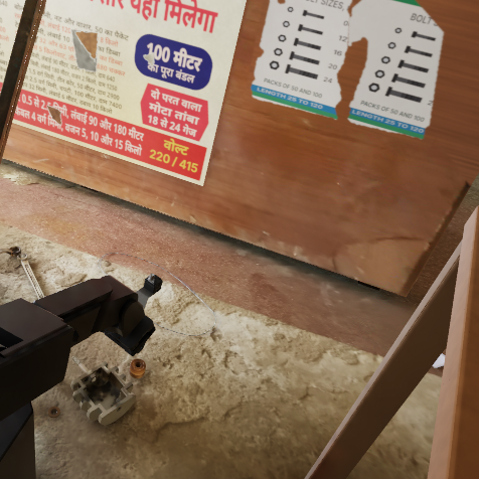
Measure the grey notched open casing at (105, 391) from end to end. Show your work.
Real span ≈ 10.4 cm
Edge pixels: (82, 410), (125, 375)
Span in pixels = √((125 - 82)² + (410 - 375)²) = 55 px
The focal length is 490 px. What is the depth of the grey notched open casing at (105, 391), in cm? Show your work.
Distance from the camera = focal length · real span / span in pixels = 490 · 10.4 / 55 = 92.7 cm
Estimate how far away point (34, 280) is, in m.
1.196
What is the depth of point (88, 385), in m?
0.982
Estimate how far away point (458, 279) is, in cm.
45.4
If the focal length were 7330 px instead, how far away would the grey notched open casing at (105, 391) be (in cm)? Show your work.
Distance from the camera = focal length · real span / span in pixels = 7330 · 10.4 / 55 = 1386.0 cm
